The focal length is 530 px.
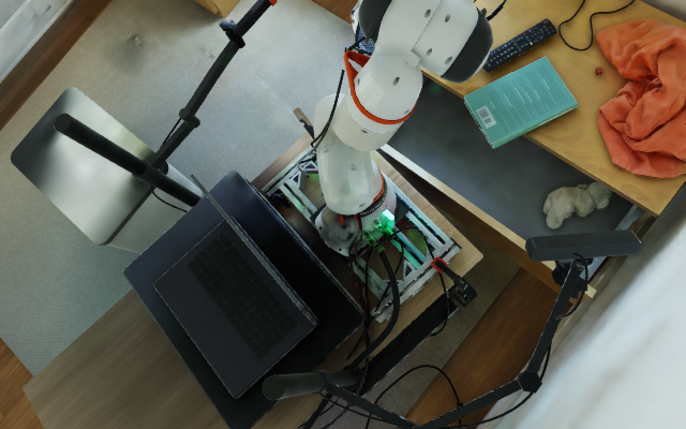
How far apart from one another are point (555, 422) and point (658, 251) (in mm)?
580

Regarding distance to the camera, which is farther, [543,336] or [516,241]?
[516,241]

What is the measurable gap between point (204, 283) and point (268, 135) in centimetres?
125.9

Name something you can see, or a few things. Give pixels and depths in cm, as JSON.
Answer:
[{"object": "black remote control", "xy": [501, 53], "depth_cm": 141.8}, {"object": "laptop", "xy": [238, 286], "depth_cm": 124.2}, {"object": "teal book", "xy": [504, 107], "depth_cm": 137.9}, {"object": "plush toy", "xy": [557, 207], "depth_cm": 146.9}]

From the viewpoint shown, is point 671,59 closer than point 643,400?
No

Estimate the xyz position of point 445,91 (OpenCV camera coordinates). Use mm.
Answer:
(328, -394, 1701)

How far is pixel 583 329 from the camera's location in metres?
1.523

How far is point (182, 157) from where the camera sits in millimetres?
2476

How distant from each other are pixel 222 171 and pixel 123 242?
535 mm

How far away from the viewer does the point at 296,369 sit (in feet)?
3.894

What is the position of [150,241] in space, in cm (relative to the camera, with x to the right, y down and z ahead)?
(-82.7, 11.8, 228.0)

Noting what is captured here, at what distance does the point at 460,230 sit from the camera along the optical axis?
2.107m

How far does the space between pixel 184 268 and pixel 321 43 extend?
1.537 metres

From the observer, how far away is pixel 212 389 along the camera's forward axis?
1213 millimetres

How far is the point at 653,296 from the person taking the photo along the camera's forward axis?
3.419 feet

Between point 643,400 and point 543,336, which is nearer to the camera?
point 643,400

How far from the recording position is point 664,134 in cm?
121.8

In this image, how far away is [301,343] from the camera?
3.938ft
